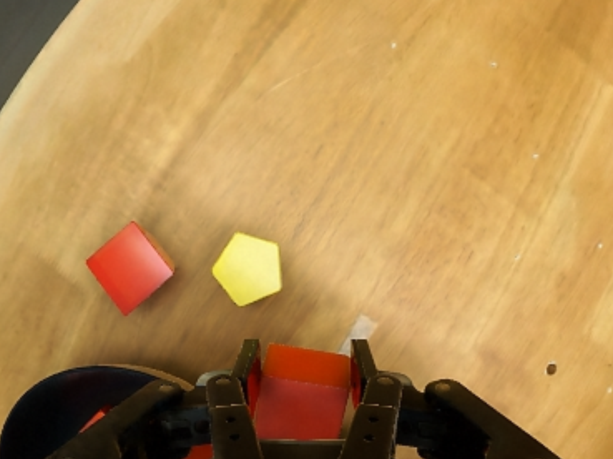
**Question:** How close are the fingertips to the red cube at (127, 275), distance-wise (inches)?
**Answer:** Straight-line range from the fingertips to the red cube at (127, 275): 4.9 in.

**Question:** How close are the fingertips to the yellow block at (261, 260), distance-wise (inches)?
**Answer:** Straight-line range from the fingertips to the yellow block at (261, 260): 2.9 in.

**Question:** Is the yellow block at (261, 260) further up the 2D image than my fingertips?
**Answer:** Yes.

